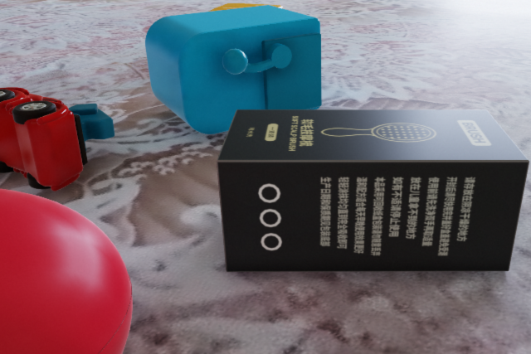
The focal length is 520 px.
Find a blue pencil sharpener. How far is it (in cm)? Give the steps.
Position in the image: (278, 42)
Edge pixels: (150, 79), (320, 60)
Size in pixels = √((320 - 150)² + (79 - 60)²) = 171 px
Actual size ≈ 8.6 cm
Depth = focal length · actual size / size in pixels = 520 · 8.6 / 171 = 26.2 cm
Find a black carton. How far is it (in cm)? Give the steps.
Position in the image: (318, 167)
Edge pixels: (219, 190), (524, 190)
Size in pixels = 524 - 219 = 305 px
Actual size ≈ 8.3 cm
Depth = focal length · actual size / size in pixels = 520 · 8.3 / 305 = 14.2 cm
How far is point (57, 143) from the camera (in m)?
0.191
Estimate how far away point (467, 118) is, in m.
0.165
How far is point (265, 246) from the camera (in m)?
0.149
